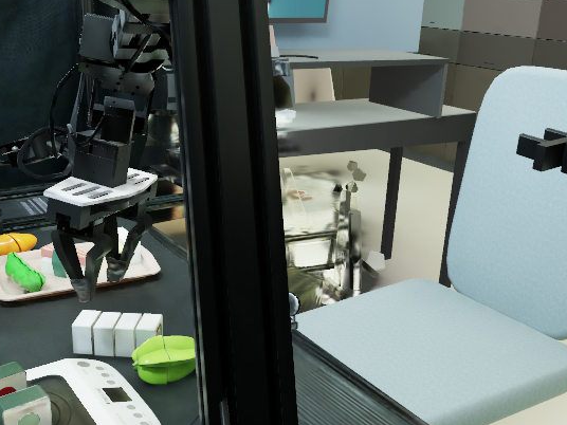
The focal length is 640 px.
The estimated distance from the green white block at (26,424) to the spot at pixel (268,57) is 40.8 centimeters.
The distance from the camera to the green pod at (28,276) minus the distance to the green toy at (183,361) comes out to 17.2 centimeters.
In the comparison between the green white block at (26,424) and the spot at pixel (268,57), the closer to the camera is the spot at pixel (268,57).
The range offset of the spot at pixel (451,311) beyond the spot at pixel (551,374) is 18.4 centimeters.
Relative to the camera, the spot at pixel (286,355) sits at a depth of 28.1 centimeters.
The spot at pixel (101,259) lies at roughly 63.0 centimeters from the camera.
Relative to the camera, the spot at pixel (31,372) sits at a depth of 63.9 centimeters.
The 3D distance between the spot at pixel (101,259) and the green pod at (28,276) comes to 28.0 centimeters.
